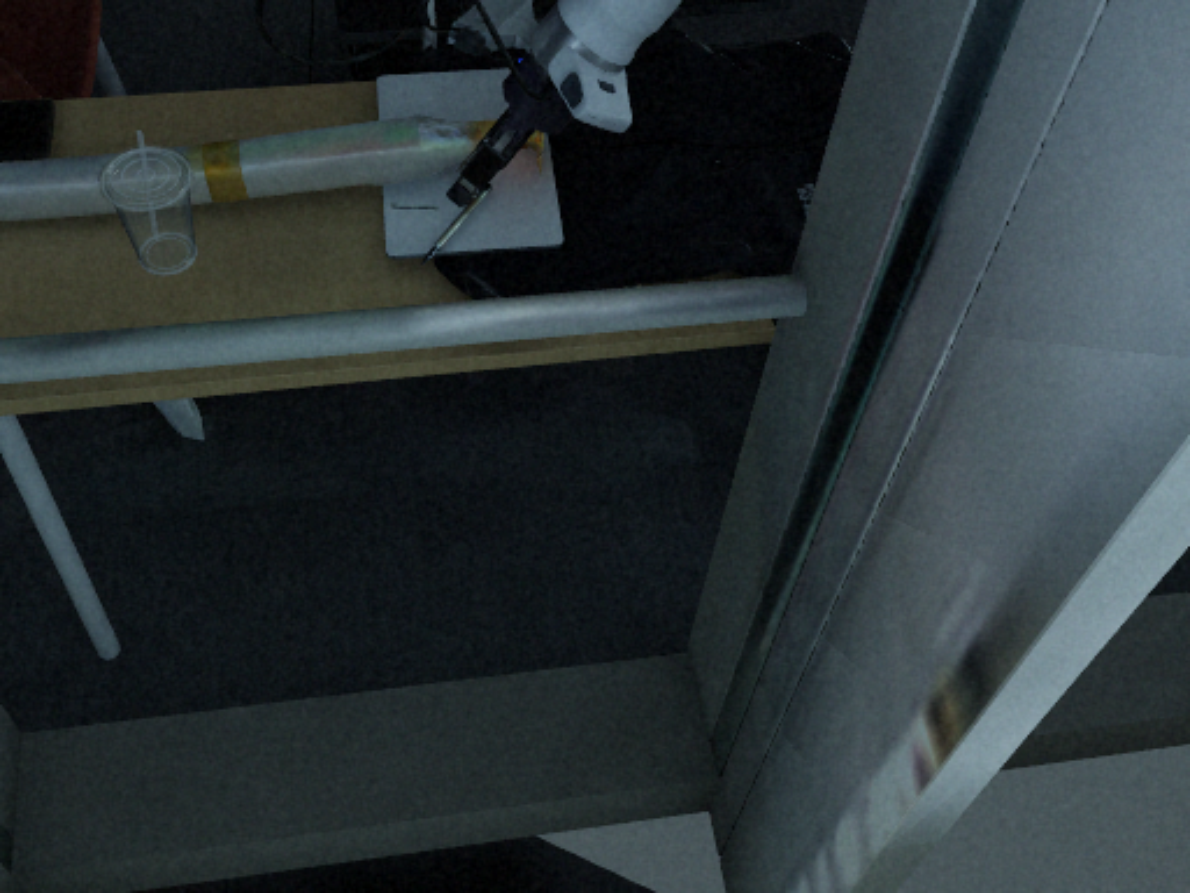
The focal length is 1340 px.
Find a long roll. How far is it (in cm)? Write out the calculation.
Location: (370, 159)
Edge pixels: (333, 127), (341, 187)
Size in pixels = sqrt((341 - 333)^2 + (187 - 127)^2) = 61 px
Actual size ≈ 6.7 cm
Depth = focal length * actual size / size in pixels = 1340 * 6.7 / 61 = 147.2 cm
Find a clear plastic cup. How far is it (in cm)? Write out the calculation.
Location: (175, 243)
Edge pixels: (130, 243), (195, 231)
Size in pixels = sqrt((195 - 130)^2 + (243 - 231)^2) = 66 px
Actual size ≈ 6.9 cm
Depth = focal length * actual size / size in pixels = 1340 * 6.9 / 66 = 140.1 cm
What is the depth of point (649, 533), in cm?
215.9
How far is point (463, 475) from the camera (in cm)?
219.8
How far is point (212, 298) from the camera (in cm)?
147.7
